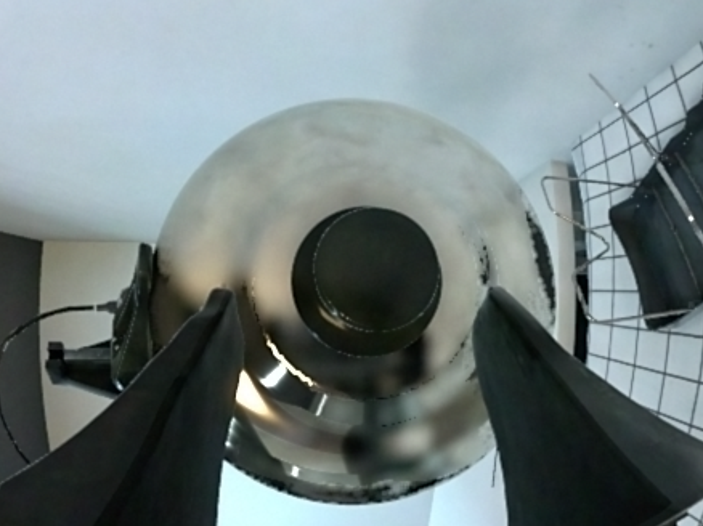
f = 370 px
<question>Tell me if the black rack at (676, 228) is further right than the fingers.</question>
<answer>Yes</answer>
<question>remaining gripper advance to the black rack? Round it.</question>
<answer>14 cm</answer>
